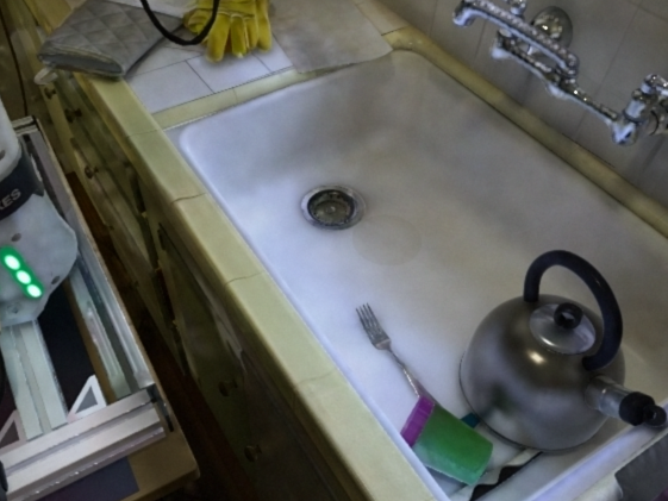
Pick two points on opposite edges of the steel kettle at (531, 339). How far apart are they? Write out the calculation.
Actual size: about 16.0 cm
Opposite edges: (495, 307), (598, 398)
Size in pixels = sqrt((598 - 495)^2 + (398 - 307)^2) = 137 px
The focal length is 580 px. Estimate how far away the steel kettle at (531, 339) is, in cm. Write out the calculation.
Distance from the camera = focal length * actual size / size in pixels = 580 * 16.0 / 137 = 67.7 cm
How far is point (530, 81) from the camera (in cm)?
87.6
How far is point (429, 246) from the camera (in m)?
0.96
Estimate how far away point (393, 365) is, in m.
0.83
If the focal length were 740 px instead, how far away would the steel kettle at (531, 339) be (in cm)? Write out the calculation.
Distance from the camera = focal length * actual size / size in pixels = 740 * 16.0 / 137 = 86.4 cm
